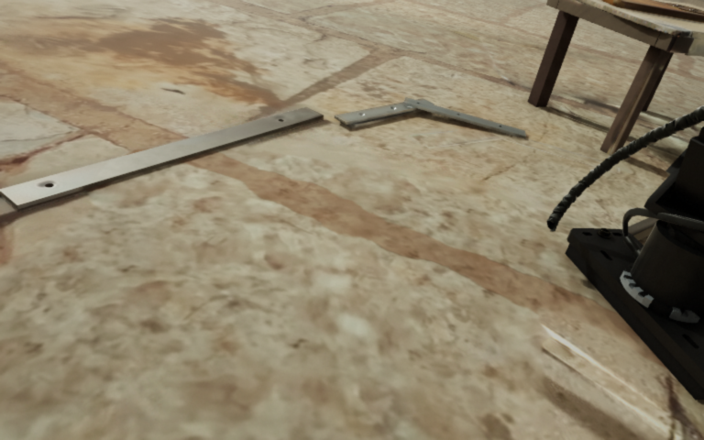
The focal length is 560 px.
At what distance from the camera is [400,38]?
1195 mm

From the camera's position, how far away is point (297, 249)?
482 millimetres

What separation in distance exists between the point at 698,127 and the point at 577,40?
60.9 cm

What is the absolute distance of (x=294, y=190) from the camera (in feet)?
1.87

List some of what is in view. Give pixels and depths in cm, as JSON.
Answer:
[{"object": "low four-legged stand", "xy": [637, 97], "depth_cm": 76.1}, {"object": "silver perforated strip", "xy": [462, 118], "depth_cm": 80.8}]

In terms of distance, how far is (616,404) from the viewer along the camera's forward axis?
0.39 meters

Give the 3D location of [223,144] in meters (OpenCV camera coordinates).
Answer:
(-0.142, -0.084, 0.619)

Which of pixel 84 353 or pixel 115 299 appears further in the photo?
pixel 115 299

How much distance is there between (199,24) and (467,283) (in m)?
0.78

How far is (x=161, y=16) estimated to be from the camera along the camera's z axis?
1.03 meters

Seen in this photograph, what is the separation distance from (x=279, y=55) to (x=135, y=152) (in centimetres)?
43.6

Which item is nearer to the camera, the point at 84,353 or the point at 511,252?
the point at 84,353

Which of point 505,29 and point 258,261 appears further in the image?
point 505,29

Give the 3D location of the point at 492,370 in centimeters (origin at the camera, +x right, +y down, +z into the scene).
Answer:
(10.0, 10.7, 39.8)

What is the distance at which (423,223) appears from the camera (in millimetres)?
557

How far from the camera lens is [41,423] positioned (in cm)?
30.5

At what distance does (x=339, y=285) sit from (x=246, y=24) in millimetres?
789

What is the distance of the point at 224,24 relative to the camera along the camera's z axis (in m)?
1.05
